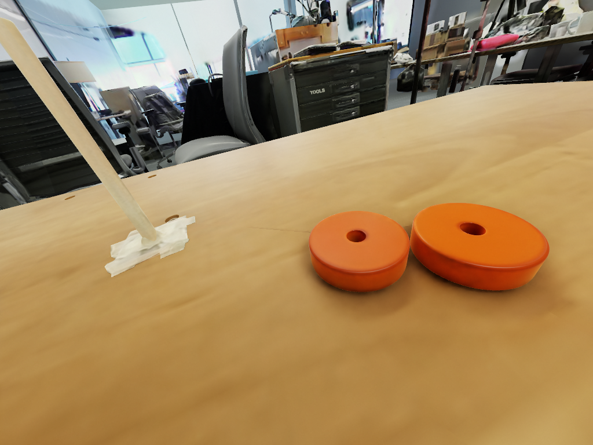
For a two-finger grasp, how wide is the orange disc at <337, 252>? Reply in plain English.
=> That'd be about 3.3cm.
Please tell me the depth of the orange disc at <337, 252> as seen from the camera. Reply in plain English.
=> I'd say 7.3cm.
